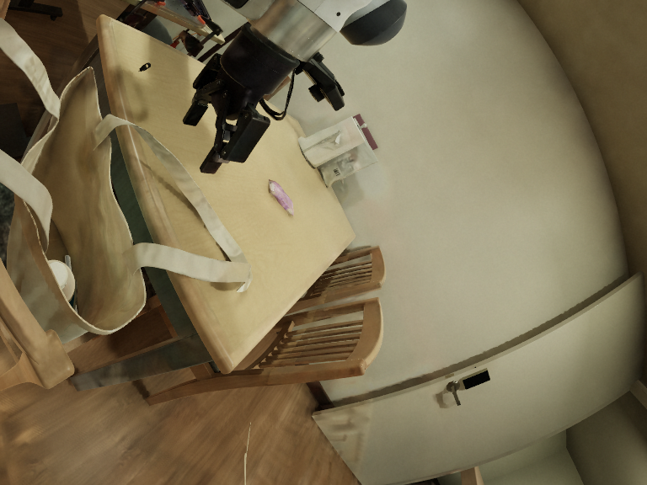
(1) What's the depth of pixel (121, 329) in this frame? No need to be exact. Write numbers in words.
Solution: ninety-three centimetres
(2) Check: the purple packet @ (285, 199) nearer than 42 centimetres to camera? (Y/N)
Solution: N
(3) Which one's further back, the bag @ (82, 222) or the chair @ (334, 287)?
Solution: the chair
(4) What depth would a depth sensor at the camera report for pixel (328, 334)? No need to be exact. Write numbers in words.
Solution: ninety-two centimetres
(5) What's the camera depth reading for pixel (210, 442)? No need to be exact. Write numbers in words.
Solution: one hundred two centimetres
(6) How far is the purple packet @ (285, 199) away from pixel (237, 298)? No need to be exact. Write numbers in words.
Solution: forty-two centimetres
